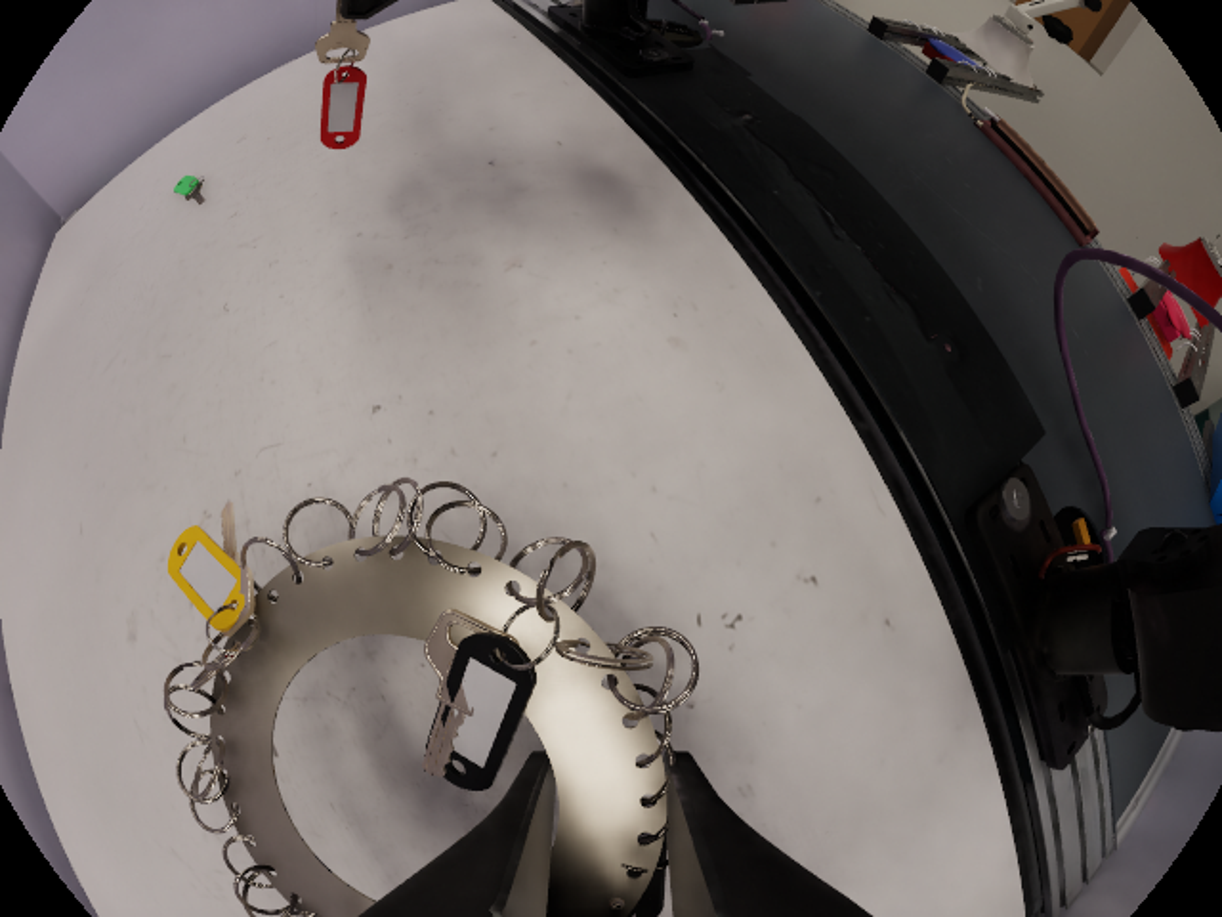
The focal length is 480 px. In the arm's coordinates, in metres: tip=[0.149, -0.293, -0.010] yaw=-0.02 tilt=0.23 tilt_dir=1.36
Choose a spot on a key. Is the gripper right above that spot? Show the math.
Key: at (346, 125)
Spot straight below the gripper: (605, 723)
Offset right in the picture: about -0.135 m
Offset up in the picture: about 0.264 m
Picture right, in the arm's axes = (cos(yaw), sin(yaw)) = (cos(-0.02), sin(-0.02)) = (1.000, -0.020)
Picture up, in the arm's axes = (-sin(yaw), cos(yaw)) = (0.020, 1.000)
Move = offset right * picture right + offset up * picture up = -0.135 * (1.000, -0.020) + 0.264 * (0.020, 1.000) = (-0.130, 0.267) m
Goal = tip + move = (0.149, -0.293) + (-0.130, 0.267) = (0.019, -0.026) m
Distance to move = sqrt((-0.130)^2 + 0.267^2) = 0.297 m
Lined up (within 0.02 m)? 0.297 >= 0.02, so no
